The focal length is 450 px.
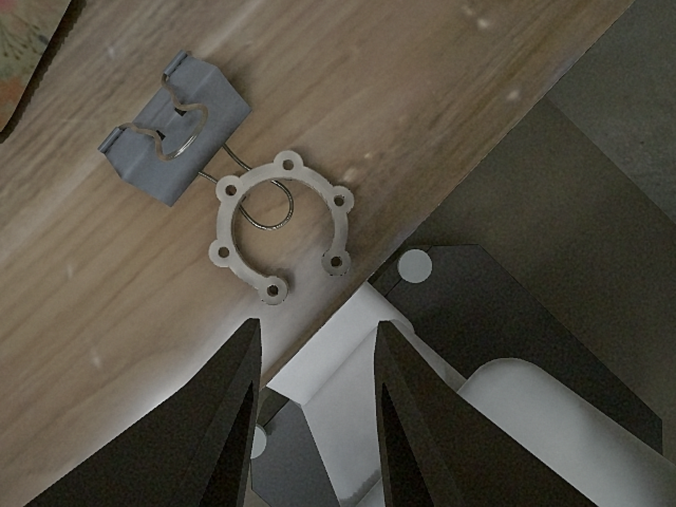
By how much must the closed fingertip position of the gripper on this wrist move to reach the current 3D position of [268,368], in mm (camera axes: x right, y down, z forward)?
(-23, 25, 70)

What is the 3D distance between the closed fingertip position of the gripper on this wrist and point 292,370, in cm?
50.1

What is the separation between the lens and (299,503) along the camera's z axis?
0.805 meters

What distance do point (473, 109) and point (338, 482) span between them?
44.0cm

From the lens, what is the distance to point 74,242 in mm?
178

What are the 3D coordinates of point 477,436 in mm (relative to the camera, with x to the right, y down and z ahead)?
(20, 26, 64)

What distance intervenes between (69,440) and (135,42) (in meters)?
0.161

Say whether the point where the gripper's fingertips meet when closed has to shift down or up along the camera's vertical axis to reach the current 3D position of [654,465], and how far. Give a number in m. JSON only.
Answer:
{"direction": "down", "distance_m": 0.127}

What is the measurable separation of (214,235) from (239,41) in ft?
0.258

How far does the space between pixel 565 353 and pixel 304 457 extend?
1.693ft

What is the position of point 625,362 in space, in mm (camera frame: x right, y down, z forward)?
(701, 266, 1088)

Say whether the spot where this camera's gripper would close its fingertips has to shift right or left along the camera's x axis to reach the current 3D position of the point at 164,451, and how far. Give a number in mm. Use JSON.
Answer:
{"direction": "left", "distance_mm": 18}

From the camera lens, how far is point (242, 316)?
18.1 cm

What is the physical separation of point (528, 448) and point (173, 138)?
1.136 ft

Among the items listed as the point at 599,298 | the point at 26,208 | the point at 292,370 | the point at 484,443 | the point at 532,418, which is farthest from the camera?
the point at 599,298

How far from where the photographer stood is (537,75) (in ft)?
0.612

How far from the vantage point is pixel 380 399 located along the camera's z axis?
0.334ft

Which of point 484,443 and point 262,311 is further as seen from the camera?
point 262,311

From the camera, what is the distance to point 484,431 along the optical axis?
65 millimetres

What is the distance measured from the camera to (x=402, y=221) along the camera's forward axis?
0.184m

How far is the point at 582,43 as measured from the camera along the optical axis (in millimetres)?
187

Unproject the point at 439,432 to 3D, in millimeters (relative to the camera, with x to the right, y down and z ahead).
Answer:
(15, 26, 64)

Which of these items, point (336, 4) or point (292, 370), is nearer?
point (336, 4)

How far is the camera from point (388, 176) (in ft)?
0.603

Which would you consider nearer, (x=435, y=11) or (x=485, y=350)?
(x=435, y=11)

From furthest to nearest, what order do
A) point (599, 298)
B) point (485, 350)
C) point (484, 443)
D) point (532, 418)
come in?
point (599, 298), point (485, 350), point (532, 418), point (484, 443)

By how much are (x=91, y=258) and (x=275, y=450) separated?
28.19 inches
